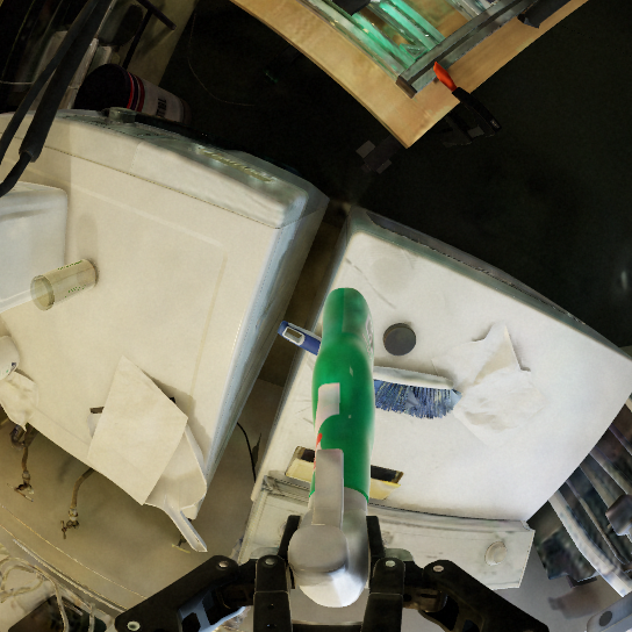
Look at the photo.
1. Tell me which of the green spray bottle at (338, 429) and the white appliance panel at (251, 198) sits nearer to the lens. Reply in plain English.
the green spray bottle
2. Tell me which of the translucent cylindrical container at (70, 274) and the flat white rectangle at (153, 442) sits nearer to the lens. Reply in plain English.
the translucent cylindrical container
3. Tell me which of the point at (261, 50) and the crumpled white tissue at (486, 415) sits nearer to the lens. Reply in plain English.
the crumpled white tissue at (486, 415)
